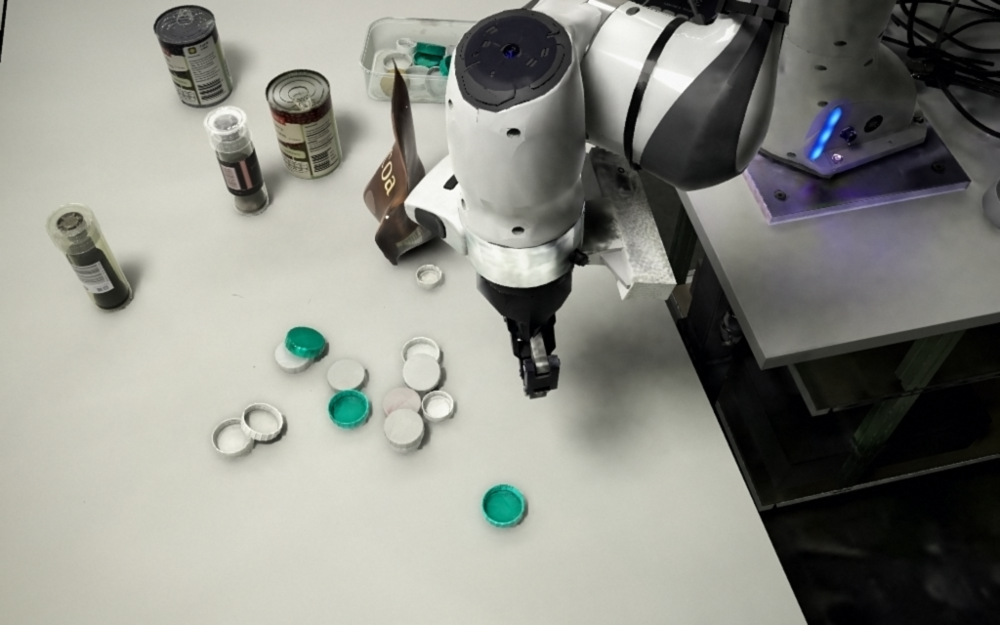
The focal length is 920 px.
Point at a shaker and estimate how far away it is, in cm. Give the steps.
Location: (76, 229)
Endpoints: (72, 267), (109, 246)
Span in pixels = √((109 - 72)² + (267 - 246)²) = 43 px
Real span ≈ 4.2 cm
Depth = focal length · real span / span in pixels = 920 · 4.2 / 43 = 89.9 cm
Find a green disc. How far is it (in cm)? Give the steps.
Location: (507, 504)
Endpoints: (502, 484), (502, 528)
Span in pixels = 528 - 484 = 44 px
Real span ≈ 4.3 cm
Depth = focal length · real span / span in pixels = 920 · 4.3 / 44 = 89.9 cm
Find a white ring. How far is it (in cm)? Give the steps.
Location: (256, 427)
Endpoints: (240, 421), (282, 421)
Span in pixels = 282 - 240 = 42 px
Real span ≈ 4.2 cm
Depth = focal length · real span / span in pixels = 920 · 4.2 / 42 = 92.0 cm
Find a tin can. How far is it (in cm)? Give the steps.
Location: (304, 107)
Endpoints: (294, 69), (313, 179)
Span in pixels = √((313 - 294)² + (179 - 69)²) = 112 px
Real span ≈ 13.2 cm
Depth = focal length · real span / span in pixels = 920 · 13.2 / 112 = 108.4 cm
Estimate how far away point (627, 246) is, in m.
0.663
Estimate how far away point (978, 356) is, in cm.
131.7
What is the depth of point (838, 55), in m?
0.987
